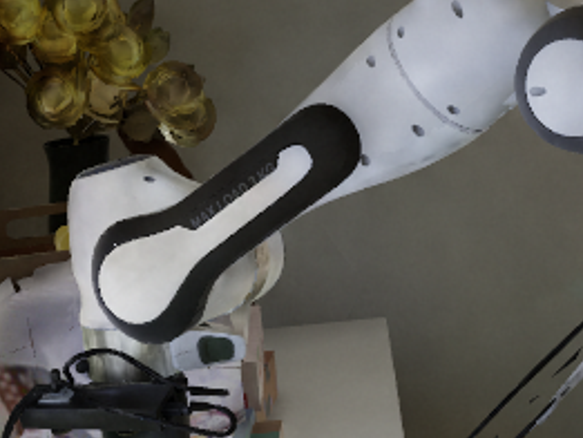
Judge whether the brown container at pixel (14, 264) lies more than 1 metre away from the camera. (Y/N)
Y
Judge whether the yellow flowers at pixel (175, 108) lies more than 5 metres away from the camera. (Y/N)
N
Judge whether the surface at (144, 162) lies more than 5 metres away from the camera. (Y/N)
N
